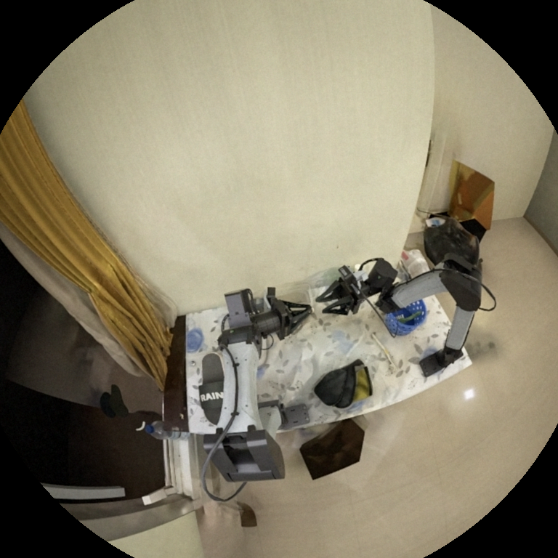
What is the depth value of the dark brown box at (315, 455), in m? A rough figure will do. Answer: 0.79
The point at (414, 288): less than 1 m from camera? Answer: Yes.
From this vantage point, how far off is the point at (183, 423), in m? A rough figure will do. Answer: 0.61
I'd like to know which is nearer the camera: the point at (317, 462) or the clear water bottle at (158, 429). Answer: clear water bottle at (158, 429)
From this vantage point, how far off is the point at (256, 354), in m? A rough figure will do. Answer: 0.39
Which one's further back, the point at (361, 383) or the point at (320, 461)? Answer: point at (320, 461)
What's the camera depth reading for the point at (397, 305), in m? A rough figure will do. Answer: 0.55
What's the straight distance from the point at (317, 462) over to the clear water bottle at (158, 429), in m? A rough figure will do. Answer: 0.73
